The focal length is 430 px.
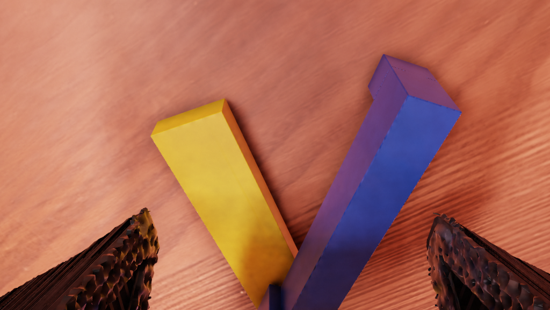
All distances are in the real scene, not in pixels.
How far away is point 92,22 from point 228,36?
0.137 ft

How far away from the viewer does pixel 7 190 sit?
6.59 inches

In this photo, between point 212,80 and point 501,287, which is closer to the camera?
point 501,287

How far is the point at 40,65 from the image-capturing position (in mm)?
140

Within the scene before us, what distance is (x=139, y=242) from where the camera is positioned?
12.4 centimetres

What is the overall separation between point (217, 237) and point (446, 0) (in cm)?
11.3

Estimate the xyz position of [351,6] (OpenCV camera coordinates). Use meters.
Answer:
(0.023, -0.045, 0.129)

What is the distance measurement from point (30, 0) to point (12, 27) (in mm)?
11

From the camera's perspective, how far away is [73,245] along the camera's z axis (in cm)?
18.3

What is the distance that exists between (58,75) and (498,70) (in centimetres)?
14.4

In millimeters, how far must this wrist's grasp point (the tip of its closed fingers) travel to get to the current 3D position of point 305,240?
27

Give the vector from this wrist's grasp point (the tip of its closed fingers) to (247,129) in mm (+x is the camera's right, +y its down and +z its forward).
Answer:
(-16, -33, 14)

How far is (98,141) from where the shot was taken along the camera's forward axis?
155mm

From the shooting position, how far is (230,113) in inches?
5.70

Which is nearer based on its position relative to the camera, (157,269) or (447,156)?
(447,156)

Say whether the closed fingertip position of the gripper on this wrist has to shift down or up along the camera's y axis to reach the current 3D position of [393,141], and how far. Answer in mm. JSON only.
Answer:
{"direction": "up", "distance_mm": 28}

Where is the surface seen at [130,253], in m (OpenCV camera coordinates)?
(-0.039, 0.027, 0.117)

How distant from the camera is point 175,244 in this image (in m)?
0.183

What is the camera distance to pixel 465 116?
5.88 inches

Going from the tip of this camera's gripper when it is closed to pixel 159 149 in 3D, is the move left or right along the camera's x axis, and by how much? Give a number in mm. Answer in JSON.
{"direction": "left", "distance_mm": 44}

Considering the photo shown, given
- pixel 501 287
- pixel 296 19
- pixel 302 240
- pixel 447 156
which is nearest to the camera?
pixel 501 287

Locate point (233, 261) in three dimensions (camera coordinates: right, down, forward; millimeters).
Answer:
(-17, 43, 173)

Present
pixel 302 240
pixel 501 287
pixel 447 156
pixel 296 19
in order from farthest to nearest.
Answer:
pixel 302 240, pixel 447 156, pixel 296 19, pixel 501 287

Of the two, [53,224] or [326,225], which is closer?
[326,225]

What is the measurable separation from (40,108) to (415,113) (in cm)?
12.3

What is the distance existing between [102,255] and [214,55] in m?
0.070

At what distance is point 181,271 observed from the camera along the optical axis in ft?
0.629
